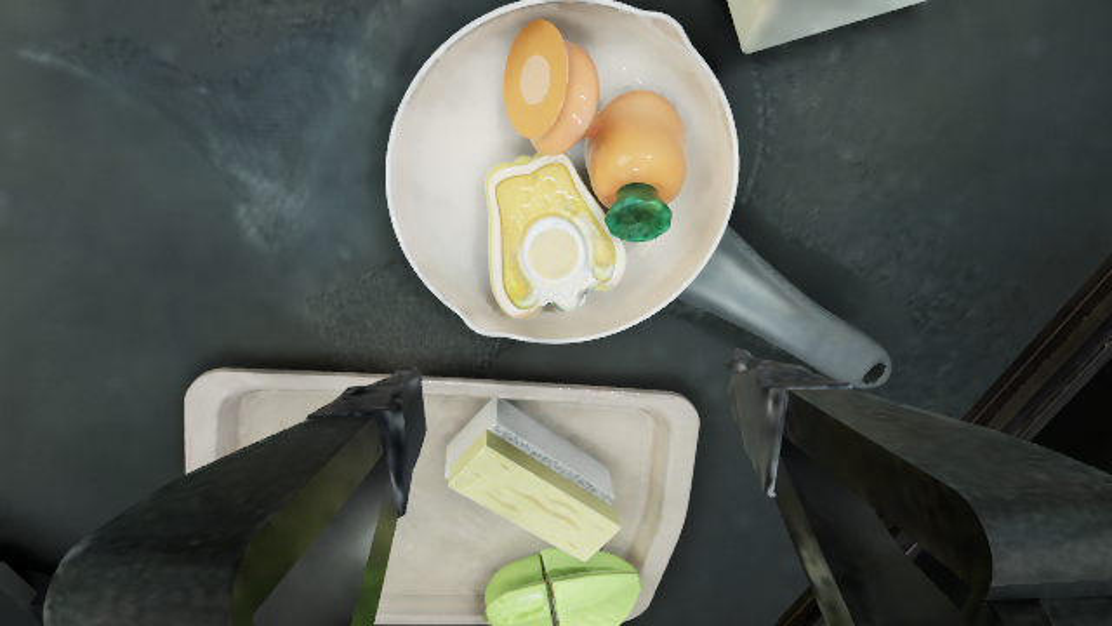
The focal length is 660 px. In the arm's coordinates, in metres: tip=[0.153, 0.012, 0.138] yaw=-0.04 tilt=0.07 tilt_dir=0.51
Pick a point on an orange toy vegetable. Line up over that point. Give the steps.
Orange toy vegetable: pixel (642, 136)
Spot straight below the gripper: (543, 225)
Error right in the image ≈ 0.034 m
Error up in the image ≈ 0.029 m
Image right, in the arm's axes = (cos(yaw), sin(yaw)) = (cos(-0.04), sin(-0.04)) = (0.999, -0.040)
Image up, in the arm's axes = (-sin(yaw), cos(yaw)) = (0.040, 0.999)
Move = error right * image right + error up * image up = 0.034 * (0.999, -0.040) + 0.029 * (0.040, 0.999) = (0.035, 0.028) m
Target = tip + move = (0.153, 0.012) + (0.035, 0.028) = (0.188, 0.040) m
Length of the move = sqrt(0.035^2 + 0.028^2) = 0.045 m
Lined up already (within 0.02 m)? 0.045 >= 0.02, so no
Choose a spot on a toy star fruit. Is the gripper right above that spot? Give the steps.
Toy star fruit: pixel (506, 592)
Spot straight below the gripper: (543, 225)
Error right in the image ≈ -0.024 m
Error up in the image ≈ -0.178 m
Image right, in the arm's axes = (cos(yaw), sin(yaw)) = (cos(-0.04), sin(-0.04)) = (0.999, -0.040)
Image up, in the arm's axes = (-sin(yaw), cos(yaw)) = (0.040, 0.999)
Move = error right * image right + error up * image up = -0.024 * (0.999, -0.040) + (-0.178) * (0.040, 0.999) = (-0.031, -0.177) m
Target = tip + move = (0.153, 0.012) + (-0.031, -0.177) = (0.122, -0.165) m
Length of the move = sqrt((-0.031)^2 + (-0.177)^2) = 0.180 m
Lined up (within 0.02 m)? 0.180 >= 0.02, so no
